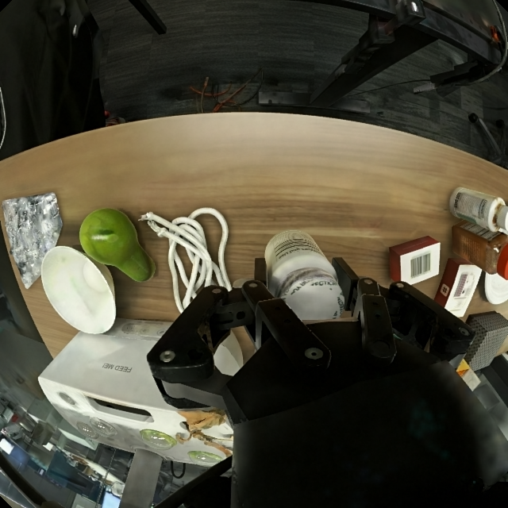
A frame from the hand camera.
The lateral shift required before the jaws line up with the white bowl seen at (86,309) is 263 mm left.
In the left-right direction, the green avocado seen at (121,244) is displaced from the claw by 167 mm left.
In the pointing direction, the distance still to close between the jaws and the white bowl seen at (86,309) is 71 mm.
The left-right offset of the small white red box seen at (423,266) with respect to the end effector is 178 mm right.
Lining my fingers up with the crinkled plastic bag seen at (37,231) takes a sideways move of 344 mm left.
The approach-axis offset between the TCP and the small white red box seen at (423,266) is 69 mm.
